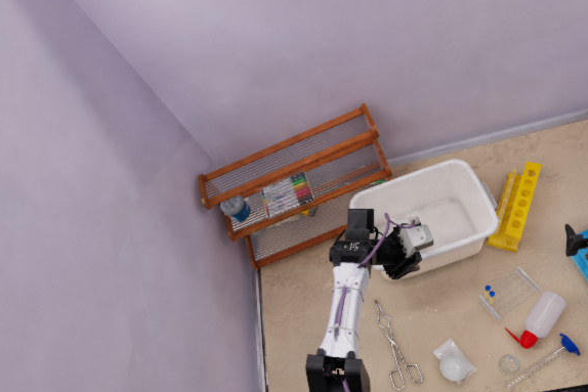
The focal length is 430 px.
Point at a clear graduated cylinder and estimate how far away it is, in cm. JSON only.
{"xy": [551, 358], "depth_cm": 100.1}
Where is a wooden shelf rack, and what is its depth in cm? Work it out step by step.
Pixel: (336, 172)
Endpoints: (225, 224), (384, 155)
Apparent span = √((384 - 225)² + (224 - 155)²) = 173 px
Physical span ≈ 49.7 cm
Depth = focal length · physical span / apparent span = 430 · 49.7 / 173 = 123.5 cm
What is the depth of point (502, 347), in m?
1.064
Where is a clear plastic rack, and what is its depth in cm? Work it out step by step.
Pixel: (517, 270)
Endpoints: (487, 309), (530, 277)
Apparent span = √((530 - 487)² + (309 - 277)²) = 54 px
Physical span ≈ 13.6 cm
Depth = focal length · physical span / apparent span = 430 · 13.6 / 54 = 108.3 cm
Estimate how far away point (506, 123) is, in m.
1.325
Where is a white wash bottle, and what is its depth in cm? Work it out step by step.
Pixel: (546, 313)
Endpoints: (532, 332), (558, 294)
Apparent span = √((558 - 532)² + (332 - 294)²) = 46 px
Physical span ≈ 11.1 cm
Depth = focal length · physical span / apparent span = 430 · 11.1 / 46 = 103.8 cm
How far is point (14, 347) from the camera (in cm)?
52.6
